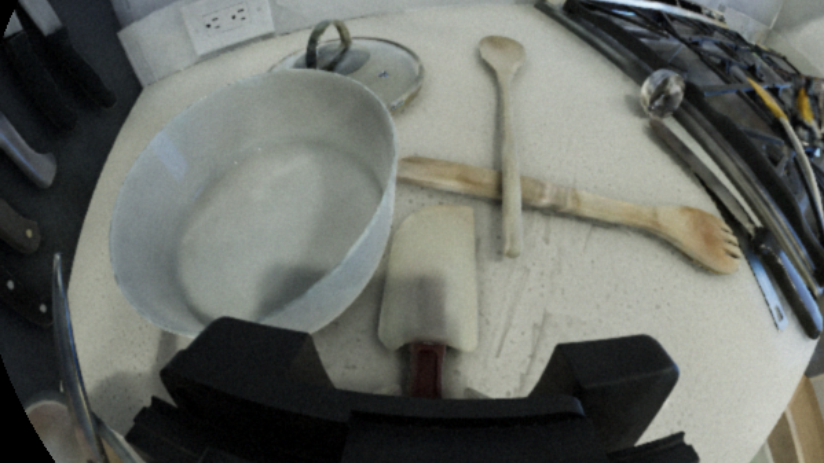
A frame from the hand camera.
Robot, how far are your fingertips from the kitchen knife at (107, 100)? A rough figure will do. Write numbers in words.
forty-four centimetres
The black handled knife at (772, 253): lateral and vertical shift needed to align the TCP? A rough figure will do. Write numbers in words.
right thirty centimetres and up three centimetres
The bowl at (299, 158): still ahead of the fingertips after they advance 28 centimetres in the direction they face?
no
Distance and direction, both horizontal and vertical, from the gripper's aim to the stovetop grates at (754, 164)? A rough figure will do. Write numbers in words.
right thirty-two centimetres and up ten centimetres
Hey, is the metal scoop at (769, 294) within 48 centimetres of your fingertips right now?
yes
